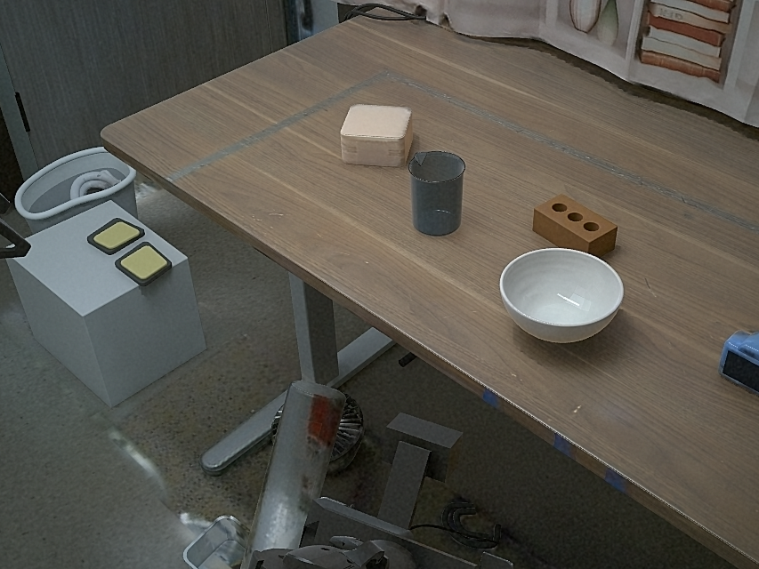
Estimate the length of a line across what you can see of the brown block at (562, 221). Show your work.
Actual span ≈ 11.6 cm
Edge pixels: (536, 206), (611, 250)
Span in the image = √((611 − 536)² + (250 − 206)²) = 87 px
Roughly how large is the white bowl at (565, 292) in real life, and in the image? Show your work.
Actual span ≈ 14.1 cm
Edge pixels: (501, 295), (623, 295)
Span in the image = 623 − 501 = 122 px
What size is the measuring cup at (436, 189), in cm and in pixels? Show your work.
Actual span ≈ 11.6 cm
Edge pixels: (436, 151), (436, 236)
Span in the image = 236 − 151 = 85 px
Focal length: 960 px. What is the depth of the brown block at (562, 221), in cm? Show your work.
Depth = focal length × actual span / span in the image = 960 × 11.6 / 87 = 128.0 cm
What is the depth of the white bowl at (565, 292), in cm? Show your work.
Depth = focal length × actual span / span in the image = 960 × 14.1 / 122 = 111.0 cm
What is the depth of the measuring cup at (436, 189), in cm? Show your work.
Depth = focal length × actual span / span in the image = 960 × 11.6 / 85 = 131.0 cm
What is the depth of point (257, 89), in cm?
166.2
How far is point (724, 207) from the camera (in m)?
1.338
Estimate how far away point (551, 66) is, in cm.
168.2
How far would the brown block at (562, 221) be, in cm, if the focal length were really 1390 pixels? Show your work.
Depth = focal length × actual span / span in the image = 1390 × 11.6 / 87 = 185.3 cm
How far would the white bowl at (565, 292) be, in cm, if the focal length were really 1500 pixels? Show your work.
Depth = focal length × actual span / span in the image = 1500 × 14.1 / 122 = 173.4 cm
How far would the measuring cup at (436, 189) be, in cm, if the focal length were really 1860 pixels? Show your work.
Depth = focal length × actual span / span in the image = 1860 × 11.6 / 85 = 253.8 cm
